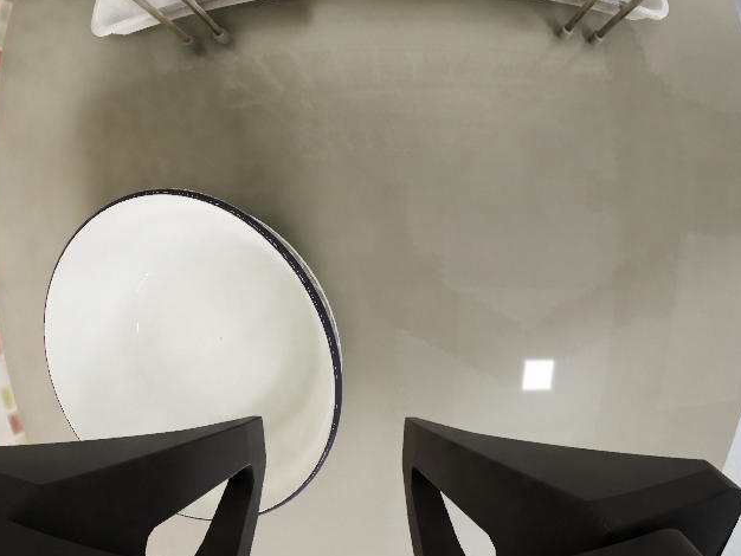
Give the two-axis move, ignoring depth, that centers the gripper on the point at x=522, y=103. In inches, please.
Adjust 3.7 in to the right and 4.9 in up.
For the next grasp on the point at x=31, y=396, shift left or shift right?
From what I can see, left.
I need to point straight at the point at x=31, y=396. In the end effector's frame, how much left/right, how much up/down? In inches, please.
Aligning the claw with the point at x=31, y=396 in the gripper's own frame takes 10.3 in to the left and 2.7 in down.
